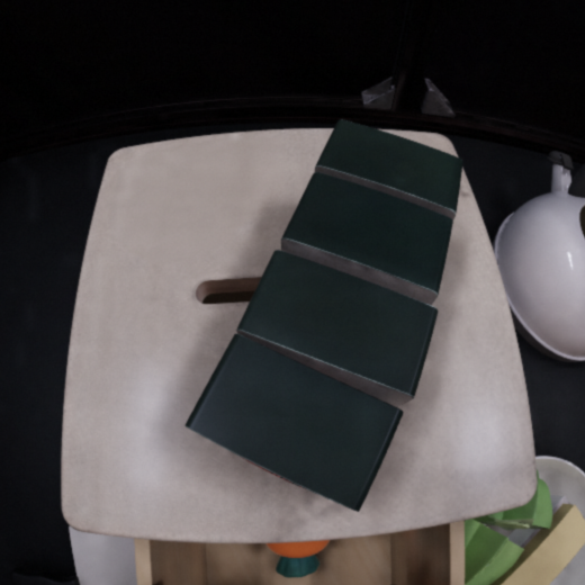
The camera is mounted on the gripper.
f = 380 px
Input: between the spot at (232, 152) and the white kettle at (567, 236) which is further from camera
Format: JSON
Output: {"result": "white kettle at (567, 236)"}
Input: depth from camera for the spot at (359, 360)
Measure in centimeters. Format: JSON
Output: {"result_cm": 6.9}
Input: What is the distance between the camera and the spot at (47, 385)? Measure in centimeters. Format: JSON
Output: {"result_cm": 21.0}
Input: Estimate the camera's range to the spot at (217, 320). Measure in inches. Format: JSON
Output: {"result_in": 4.4}
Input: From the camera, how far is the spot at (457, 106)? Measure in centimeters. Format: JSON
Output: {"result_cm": 30.7}
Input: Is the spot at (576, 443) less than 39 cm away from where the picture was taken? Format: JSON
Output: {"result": true}
